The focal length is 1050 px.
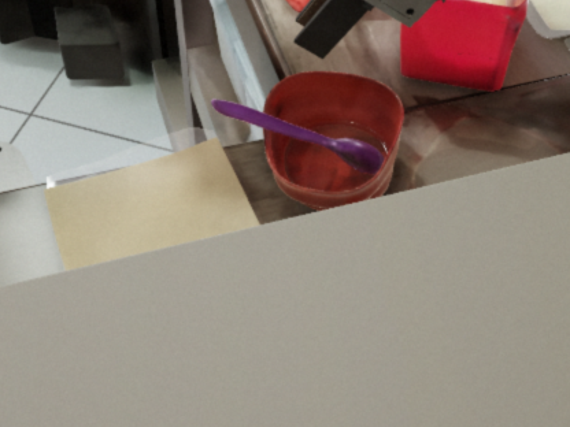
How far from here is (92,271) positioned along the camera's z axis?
487 millimetres

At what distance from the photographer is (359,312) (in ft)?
1.549

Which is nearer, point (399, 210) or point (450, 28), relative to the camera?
point (399, 210)

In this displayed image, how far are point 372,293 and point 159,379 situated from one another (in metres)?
0.102

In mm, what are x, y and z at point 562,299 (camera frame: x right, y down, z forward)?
(126, 39, 476)

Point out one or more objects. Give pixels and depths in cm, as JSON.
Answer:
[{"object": "purple plastic spoon", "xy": [354, 156], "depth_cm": 90.5}]

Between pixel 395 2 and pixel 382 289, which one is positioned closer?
pixel 382 289

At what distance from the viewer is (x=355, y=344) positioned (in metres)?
0.462

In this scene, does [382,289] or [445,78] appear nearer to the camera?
[382,289]

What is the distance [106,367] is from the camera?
0.455 metres

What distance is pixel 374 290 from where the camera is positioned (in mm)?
480

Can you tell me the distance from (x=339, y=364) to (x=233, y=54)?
3.180 ft

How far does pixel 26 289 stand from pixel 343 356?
14.6 cm

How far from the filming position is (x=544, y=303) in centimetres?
47.5

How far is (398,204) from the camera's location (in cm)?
51.1

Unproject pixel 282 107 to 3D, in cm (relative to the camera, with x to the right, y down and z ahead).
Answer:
(-0.2, -9.5, 93.6)

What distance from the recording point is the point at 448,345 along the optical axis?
1.513 ft

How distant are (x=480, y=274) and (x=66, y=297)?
0.619 feet
